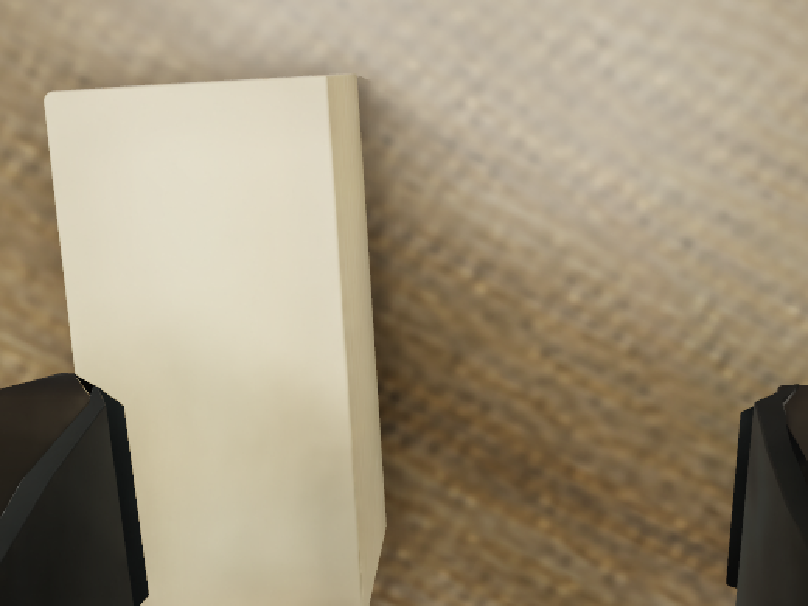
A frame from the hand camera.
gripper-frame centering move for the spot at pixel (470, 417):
0.2 cm to the right, then 2.3 cm down.
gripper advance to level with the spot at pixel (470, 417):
5.2 cm.
